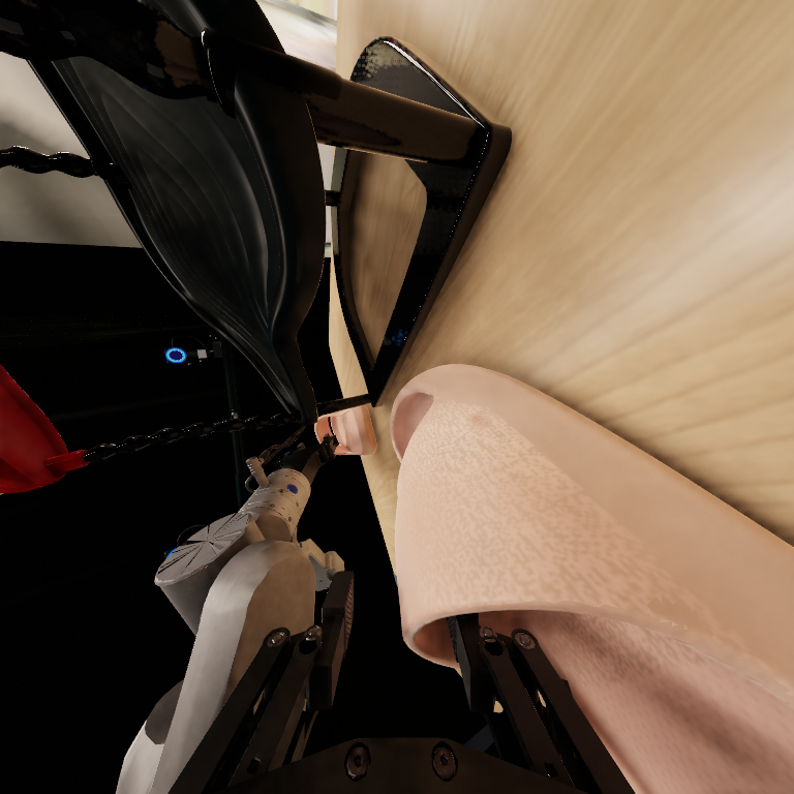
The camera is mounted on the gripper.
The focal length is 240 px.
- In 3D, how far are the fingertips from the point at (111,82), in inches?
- That's about 12 inches.
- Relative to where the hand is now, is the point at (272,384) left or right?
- Left, that's it.
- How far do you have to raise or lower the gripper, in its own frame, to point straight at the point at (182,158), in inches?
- Go 8 inches up.
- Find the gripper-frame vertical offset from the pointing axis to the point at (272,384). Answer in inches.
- Move 4 inches up.
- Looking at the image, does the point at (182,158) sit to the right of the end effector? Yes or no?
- no
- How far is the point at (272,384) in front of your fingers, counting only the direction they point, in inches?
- Around 8 inches forward.
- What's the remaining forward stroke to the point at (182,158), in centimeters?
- About 3 centimeters.
